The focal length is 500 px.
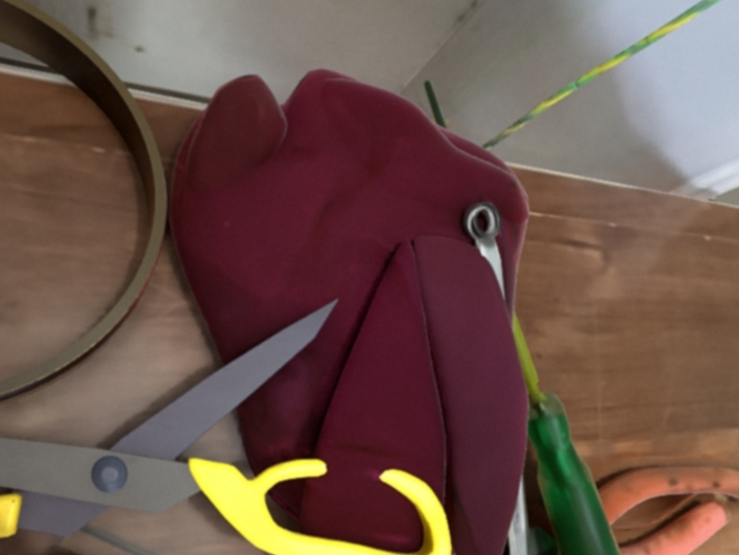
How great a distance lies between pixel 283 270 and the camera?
8.85 inches

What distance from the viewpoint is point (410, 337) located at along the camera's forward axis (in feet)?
0.743

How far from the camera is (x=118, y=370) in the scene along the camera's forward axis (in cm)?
20.7

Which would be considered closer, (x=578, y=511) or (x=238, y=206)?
(x=238, y=206)

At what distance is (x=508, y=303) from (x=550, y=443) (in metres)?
0.078

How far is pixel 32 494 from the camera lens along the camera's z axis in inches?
6.24

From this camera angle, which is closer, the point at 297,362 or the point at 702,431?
the point at 297,362

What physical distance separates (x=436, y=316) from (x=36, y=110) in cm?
20.8

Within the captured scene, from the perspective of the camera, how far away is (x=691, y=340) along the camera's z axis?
1.395 feet

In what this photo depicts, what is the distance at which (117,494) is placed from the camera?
0.167 metres

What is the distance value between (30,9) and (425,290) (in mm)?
209

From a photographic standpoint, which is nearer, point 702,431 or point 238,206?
point 238,206

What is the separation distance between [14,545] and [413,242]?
0.705 feet

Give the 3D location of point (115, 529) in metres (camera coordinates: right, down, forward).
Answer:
(-0.105, 0.104, 0.186)

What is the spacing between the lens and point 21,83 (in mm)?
225

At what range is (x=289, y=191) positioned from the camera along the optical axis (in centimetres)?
23.5

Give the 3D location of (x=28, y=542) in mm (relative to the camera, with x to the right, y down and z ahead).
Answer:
(-133, 103, 169)

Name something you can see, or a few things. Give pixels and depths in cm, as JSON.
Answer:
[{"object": "green handled screwdriver", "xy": [552, 440], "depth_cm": 27.8}, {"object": "pliers", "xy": [680, 481], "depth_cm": 34.2}, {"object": "silver wrench", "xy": [520, 519], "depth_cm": 25.6}, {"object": "yellow handled scissors", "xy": [61, 497], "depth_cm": 16.2}]
